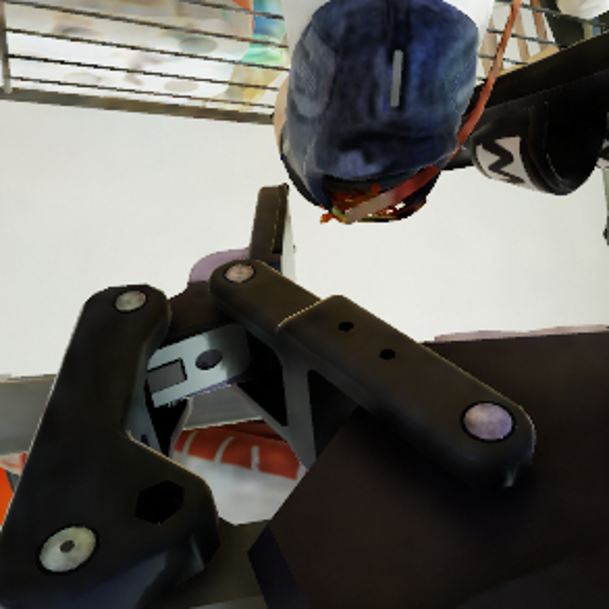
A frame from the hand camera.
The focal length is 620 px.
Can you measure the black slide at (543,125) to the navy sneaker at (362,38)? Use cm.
21.1 centimeters.

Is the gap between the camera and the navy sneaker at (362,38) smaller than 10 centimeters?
No.

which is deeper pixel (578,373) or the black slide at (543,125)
The black slide at (543,125).

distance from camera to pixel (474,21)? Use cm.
25.2 centimeters.

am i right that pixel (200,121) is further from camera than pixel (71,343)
Yes.

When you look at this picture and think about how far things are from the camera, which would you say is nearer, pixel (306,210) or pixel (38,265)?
Pixel (38,265).

